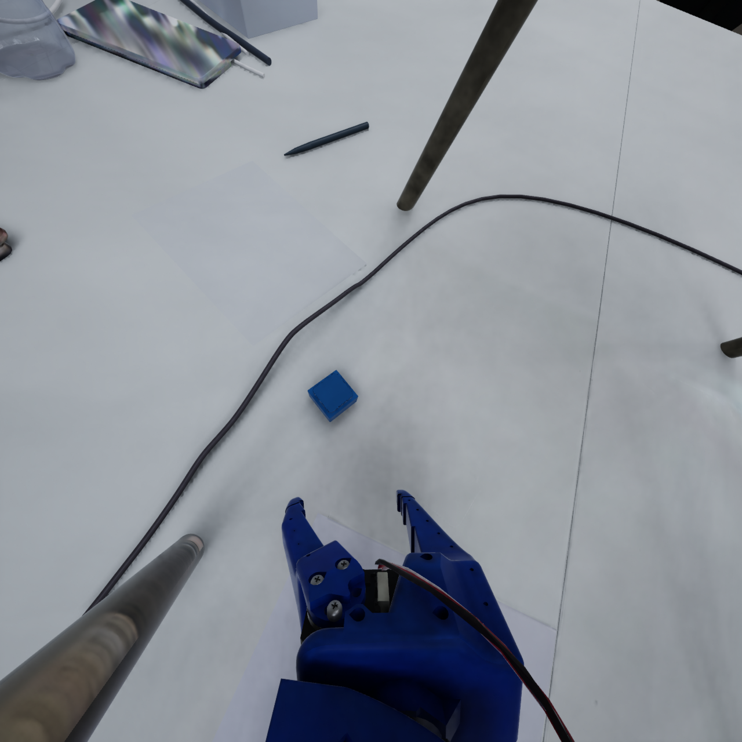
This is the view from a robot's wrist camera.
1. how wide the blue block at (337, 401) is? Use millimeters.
33 millimeters
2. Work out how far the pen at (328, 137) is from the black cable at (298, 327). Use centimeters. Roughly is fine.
31 centimeters
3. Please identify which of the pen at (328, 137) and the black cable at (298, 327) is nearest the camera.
the black cable
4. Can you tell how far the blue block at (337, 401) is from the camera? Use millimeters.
227 millimeters
